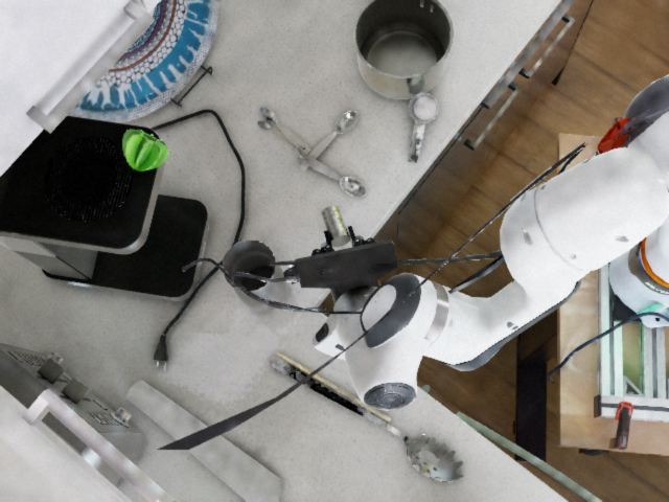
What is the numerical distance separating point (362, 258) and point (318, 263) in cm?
6.2

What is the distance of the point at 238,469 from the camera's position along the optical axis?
1.24 meters

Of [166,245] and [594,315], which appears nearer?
[166,245]

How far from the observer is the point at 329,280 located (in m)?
1.11

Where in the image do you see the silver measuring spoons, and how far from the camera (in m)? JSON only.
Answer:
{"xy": [348, 184], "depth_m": 1.392}

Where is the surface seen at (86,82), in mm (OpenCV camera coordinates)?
(-272, -185, 872)

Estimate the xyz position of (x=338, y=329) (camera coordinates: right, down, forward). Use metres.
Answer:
(0.005, 0.111, 1.123)

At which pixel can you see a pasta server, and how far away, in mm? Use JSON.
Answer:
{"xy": [444, 470], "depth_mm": 1251}

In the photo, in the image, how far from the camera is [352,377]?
1.05 m

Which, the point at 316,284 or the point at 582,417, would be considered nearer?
the point at 316,284

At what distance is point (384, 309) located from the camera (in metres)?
1.02

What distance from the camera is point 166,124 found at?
56.55 inches

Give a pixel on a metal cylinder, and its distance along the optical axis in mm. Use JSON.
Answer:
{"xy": [338, 235], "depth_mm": 1275}

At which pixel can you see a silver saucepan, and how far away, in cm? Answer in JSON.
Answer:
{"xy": [399, 44], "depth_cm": 145.8}

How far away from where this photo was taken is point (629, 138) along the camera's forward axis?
2.819 feet

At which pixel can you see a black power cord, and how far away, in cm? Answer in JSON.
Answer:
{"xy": [235, 241], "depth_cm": 136.3}

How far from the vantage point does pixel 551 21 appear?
1.54 meters

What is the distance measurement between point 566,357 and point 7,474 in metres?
1.09

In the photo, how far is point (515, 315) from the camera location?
99.3cm

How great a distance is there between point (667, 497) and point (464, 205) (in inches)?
37.44

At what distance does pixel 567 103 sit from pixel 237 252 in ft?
4.96

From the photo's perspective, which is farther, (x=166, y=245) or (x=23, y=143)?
(x=166, y=245)
